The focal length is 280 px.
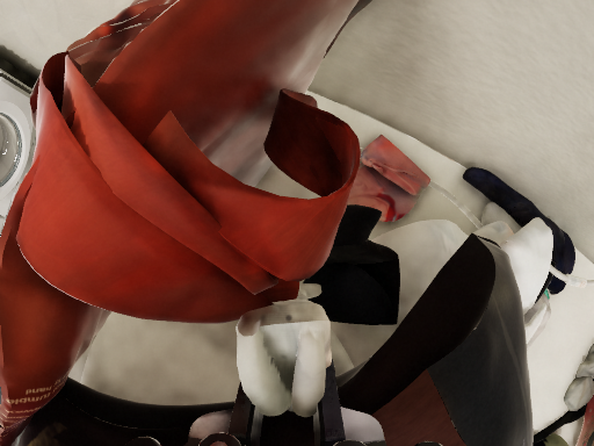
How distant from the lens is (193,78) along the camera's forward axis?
0.221ft

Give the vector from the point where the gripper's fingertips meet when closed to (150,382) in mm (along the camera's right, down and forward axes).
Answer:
(-92, 44, 47)

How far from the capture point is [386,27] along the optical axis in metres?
0.179

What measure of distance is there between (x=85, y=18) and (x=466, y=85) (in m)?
0.584

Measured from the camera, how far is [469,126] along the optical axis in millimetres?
241

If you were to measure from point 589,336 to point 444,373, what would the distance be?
1.648ft

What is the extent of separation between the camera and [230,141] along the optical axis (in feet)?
0.423

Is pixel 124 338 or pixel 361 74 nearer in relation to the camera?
pixel 124 338

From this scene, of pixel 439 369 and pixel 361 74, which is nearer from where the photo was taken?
pixel 439 369

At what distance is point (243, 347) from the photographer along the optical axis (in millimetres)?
78

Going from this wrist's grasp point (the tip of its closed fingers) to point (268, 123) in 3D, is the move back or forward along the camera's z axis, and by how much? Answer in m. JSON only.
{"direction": "forward", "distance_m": 0.064}

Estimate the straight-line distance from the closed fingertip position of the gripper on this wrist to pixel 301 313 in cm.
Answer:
3.4

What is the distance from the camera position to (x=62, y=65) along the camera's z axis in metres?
0.070

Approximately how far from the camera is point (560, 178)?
20.9 centimetres

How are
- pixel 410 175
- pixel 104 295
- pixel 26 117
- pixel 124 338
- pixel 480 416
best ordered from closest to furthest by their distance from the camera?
pixel 104 295 < pixel 480 416 < pixel 124 338 < pixel 410 175 < pixel 26 117

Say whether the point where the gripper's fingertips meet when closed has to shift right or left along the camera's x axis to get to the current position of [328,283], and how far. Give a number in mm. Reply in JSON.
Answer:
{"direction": "right", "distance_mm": 25}

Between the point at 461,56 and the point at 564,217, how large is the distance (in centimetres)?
28.1

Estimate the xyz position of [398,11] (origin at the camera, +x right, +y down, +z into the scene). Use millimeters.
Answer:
(74, -155, 158)

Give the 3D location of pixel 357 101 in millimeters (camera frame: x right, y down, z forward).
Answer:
(72, -144, 310)

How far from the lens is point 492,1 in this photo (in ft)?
0.350

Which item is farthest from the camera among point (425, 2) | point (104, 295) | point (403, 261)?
point (403, 261)

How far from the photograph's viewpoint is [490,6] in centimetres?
11.1

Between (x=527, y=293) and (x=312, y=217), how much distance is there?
236mm

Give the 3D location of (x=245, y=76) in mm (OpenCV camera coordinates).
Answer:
(-18, -51, 89)

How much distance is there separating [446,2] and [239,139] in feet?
0.539

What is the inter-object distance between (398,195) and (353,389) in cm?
23.5
